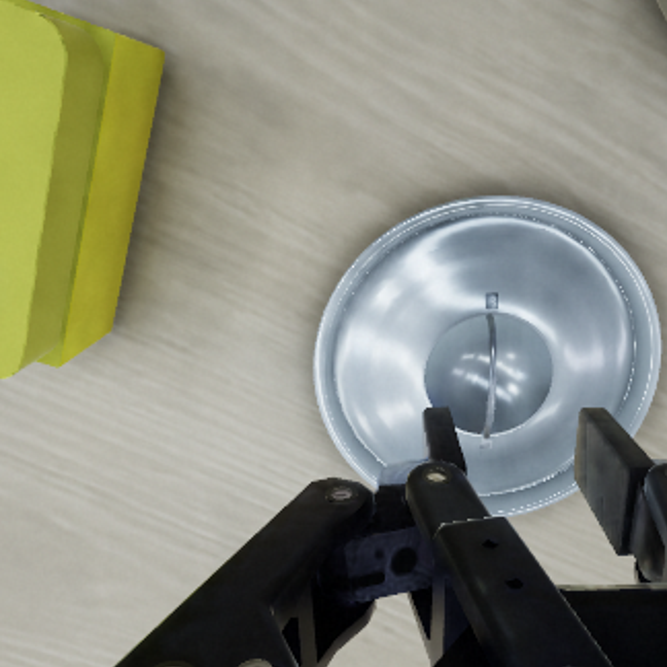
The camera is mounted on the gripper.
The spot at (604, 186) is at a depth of twenty-one centimetres.
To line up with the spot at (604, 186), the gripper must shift right.
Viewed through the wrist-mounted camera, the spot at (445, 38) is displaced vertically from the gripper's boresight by eleven centimetres up.
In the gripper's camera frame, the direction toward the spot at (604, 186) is up.
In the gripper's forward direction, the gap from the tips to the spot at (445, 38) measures six centimetres.
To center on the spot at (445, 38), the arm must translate left.
